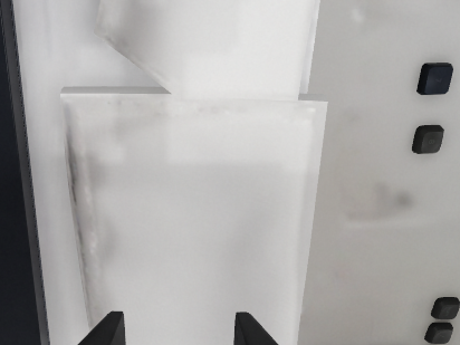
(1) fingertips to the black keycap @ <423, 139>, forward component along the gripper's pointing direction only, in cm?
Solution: Estimated 20.8 centimetres.
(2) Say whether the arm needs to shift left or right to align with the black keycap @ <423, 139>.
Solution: For the black keycap @ <423, 139>, it's right.
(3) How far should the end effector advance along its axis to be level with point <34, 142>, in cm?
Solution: Roughly 4.9 centimetres ahead of the tips.
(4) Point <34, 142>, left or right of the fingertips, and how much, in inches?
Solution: Around 1.7 inches left.
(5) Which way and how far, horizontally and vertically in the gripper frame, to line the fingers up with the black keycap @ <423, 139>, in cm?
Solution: Shift 14.8 centimetres right and 2.8 centimetres down.
